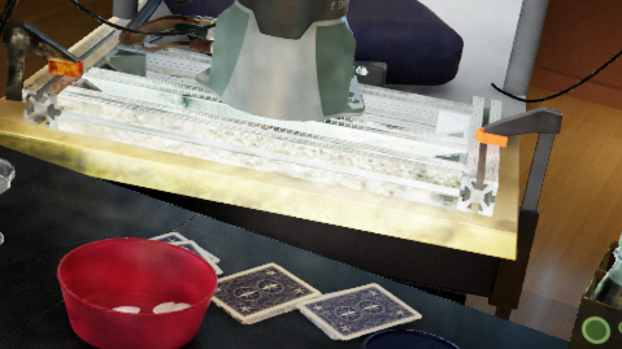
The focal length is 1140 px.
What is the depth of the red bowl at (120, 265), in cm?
81.9
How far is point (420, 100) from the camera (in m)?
1.390
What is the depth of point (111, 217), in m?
1.035
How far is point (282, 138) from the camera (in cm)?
120.1
